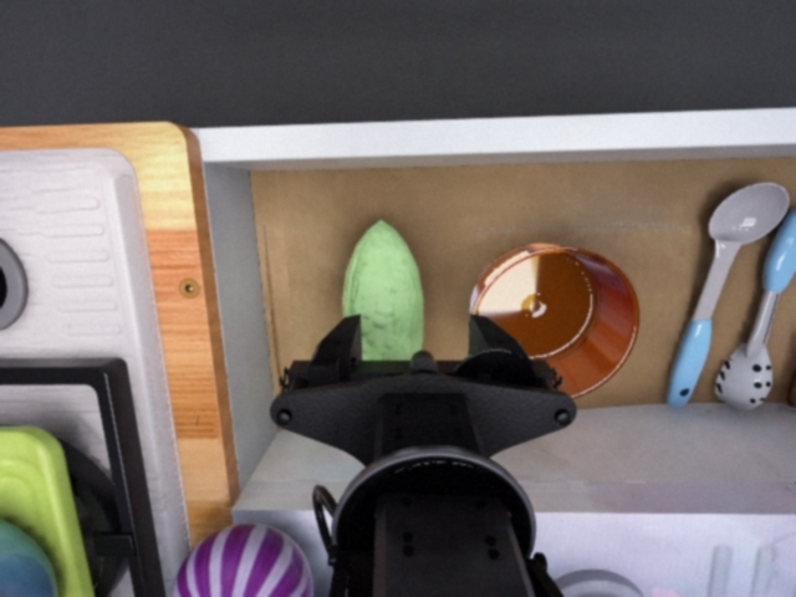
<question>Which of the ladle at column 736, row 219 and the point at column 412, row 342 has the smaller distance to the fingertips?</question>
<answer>the point at column 412, row 342</answer>
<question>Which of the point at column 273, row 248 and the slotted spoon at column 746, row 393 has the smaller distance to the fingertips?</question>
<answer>the point at column 273, row 248</answer>
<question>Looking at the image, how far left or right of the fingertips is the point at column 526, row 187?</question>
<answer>right 62 mm</answer>
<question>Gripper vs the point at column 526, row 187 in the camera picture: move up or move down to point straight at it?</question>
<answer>up</answer>
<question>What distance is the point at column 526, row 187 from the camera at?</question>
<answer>~239 mm</answer>
